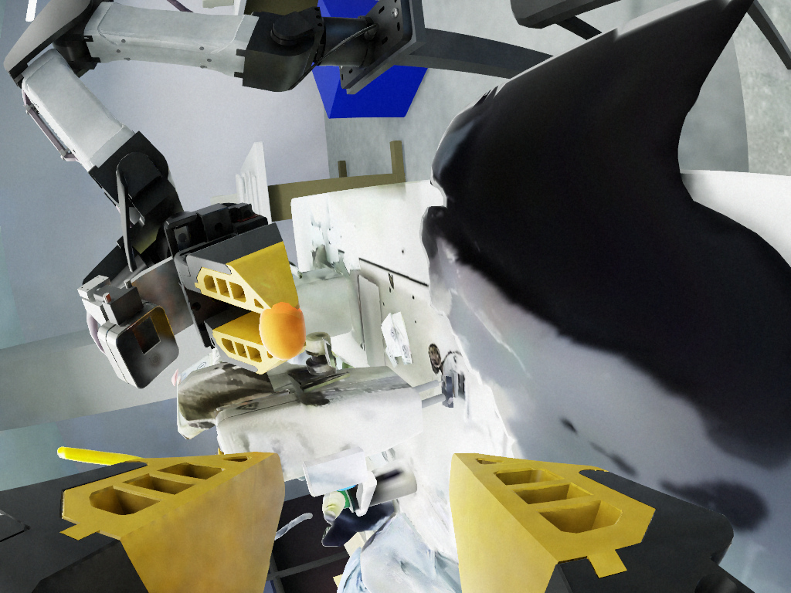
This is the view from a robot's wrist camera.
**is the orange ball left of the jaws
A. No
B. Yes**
B

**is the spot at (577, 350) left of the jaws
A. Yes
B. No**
B

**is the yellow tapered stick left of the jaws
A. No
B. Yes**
B

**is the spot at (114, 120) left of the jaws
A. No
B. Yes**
B

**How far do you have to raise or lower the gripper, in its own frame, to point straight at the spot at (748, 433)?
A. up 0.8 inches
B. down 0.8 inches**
B

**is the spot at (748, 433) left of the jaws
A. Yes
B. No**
B

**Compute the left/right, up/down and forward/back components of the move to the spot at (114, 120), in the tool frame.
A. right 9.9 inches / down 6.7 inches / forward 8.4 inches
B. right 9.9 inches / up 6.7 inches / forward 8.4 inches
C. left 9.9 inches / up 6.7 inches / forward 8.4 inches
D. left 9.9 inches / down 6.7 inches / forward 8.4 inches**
C

